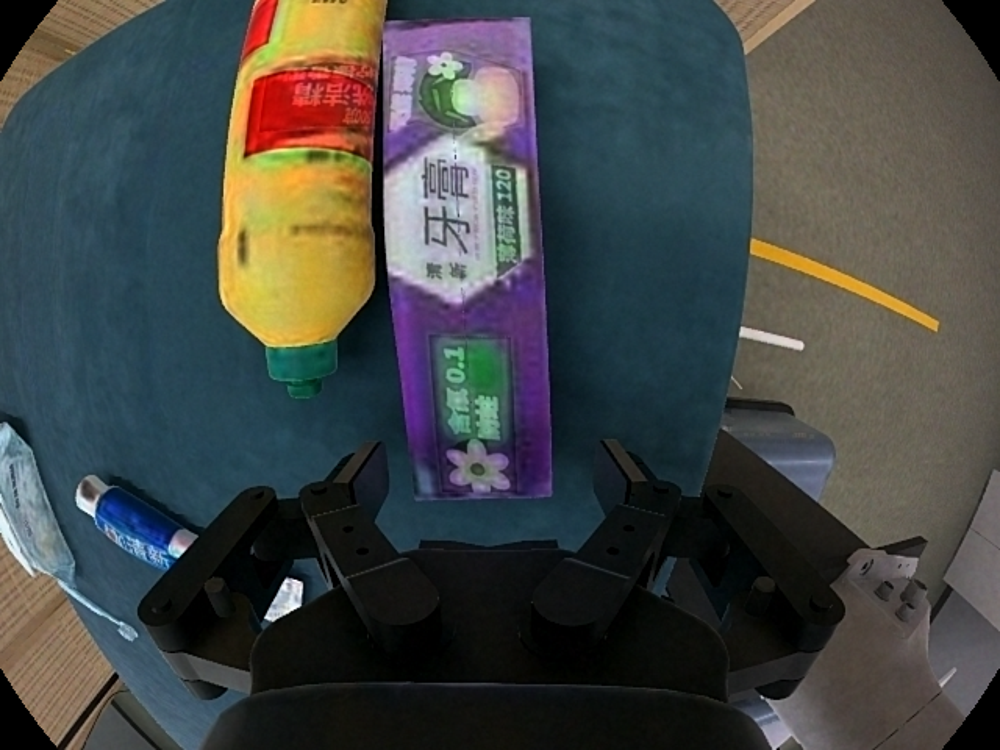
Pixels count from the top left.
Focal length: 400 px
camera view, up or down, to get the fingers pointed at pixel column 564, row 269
up
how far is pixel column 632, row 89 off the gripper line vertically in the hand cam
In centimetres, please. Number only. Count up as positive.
+16.2
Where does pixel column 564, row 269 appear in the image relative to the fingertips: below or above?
above
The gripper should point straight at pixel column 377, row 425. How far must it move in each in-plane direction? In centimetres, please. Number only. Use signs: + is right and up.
-5.4, +0.2
